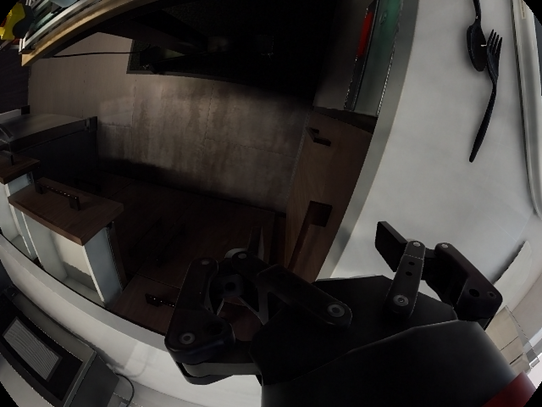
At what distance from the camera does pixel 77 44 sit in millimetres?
773

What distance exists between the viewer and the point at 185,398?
0.61 m

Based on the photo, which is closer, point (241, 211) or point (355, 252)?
point (355, 252)

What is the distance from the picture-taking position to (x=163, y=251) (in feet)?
2.05

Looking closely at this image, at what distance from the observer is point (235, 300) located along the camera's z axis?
572 mm

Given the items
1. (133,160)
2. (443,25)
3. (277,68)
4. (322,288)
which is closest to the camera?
(322,288)

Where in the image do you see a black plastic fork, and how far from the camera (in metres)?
(483,126), 0.136 metres

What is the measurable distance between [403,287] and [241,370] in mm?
67

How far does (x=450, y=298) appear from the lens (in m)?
0.09

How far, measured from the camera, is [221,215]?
37.21 inches

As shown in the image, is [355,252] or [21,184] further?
[21,184]

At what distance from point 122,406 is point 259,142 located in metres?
1.38

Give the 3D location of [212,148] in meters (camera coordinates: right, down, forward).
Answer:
(-0.285, -0.268, 1.049)

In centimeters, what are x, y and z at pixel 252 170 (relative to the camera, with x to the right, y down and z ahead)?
(-8.9, -16.4, 108.2)

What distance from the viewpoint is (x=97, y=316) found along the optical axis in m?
0.38

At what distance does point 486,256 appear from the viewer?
209 millimetres

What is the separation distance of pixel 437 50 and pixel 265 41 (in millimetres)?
792

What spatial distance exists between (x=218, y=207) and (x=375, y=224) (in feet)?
2.86
